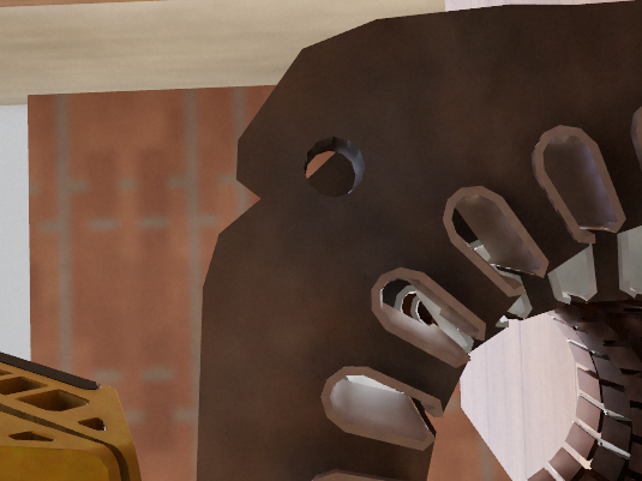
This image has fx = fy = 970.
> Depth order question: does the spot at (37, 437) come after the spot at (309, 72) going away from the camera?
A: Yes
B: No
A
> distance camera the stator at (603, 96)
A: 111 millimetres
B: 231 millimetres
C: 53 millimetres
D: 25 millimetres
A
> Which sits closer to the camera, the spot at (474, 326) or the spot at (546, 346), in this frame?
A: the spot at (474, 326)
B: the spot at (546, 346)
A
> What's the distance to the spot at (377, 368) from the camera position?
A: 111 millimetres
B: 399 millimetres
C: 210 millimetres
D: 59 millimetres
A
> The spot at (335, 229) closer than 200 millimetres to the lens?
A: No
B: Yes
B
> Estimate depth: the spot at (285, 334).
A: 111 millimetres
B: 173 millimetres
A
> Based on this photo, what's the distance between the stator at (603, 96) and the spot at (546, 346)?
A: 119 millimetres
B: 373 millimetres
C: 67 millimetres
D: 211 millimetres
B
